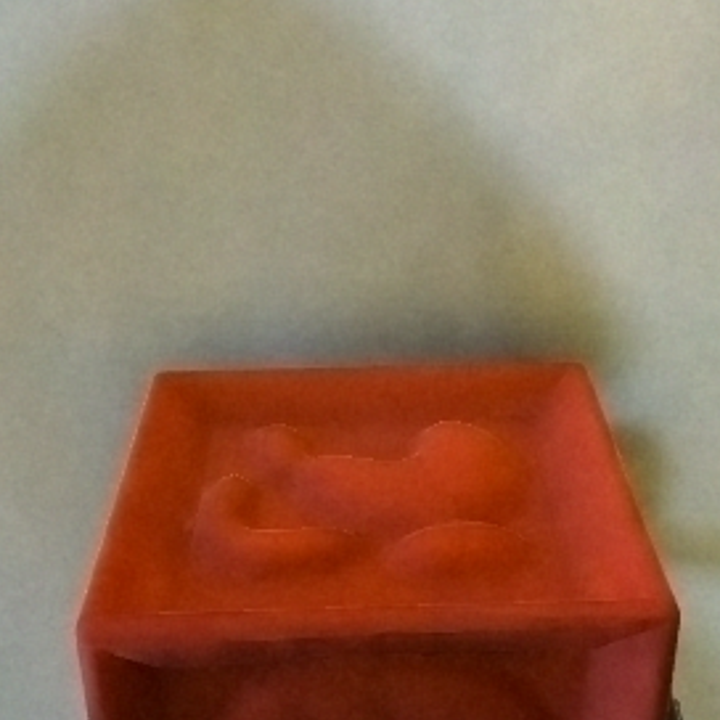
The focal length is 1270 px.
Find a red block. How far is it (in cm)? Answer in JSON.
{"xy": [477, 591], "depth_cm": 12.1}
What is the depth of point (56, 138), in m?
0.16
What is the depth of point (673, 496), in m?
0.19
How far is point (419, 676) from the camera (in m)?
0.12
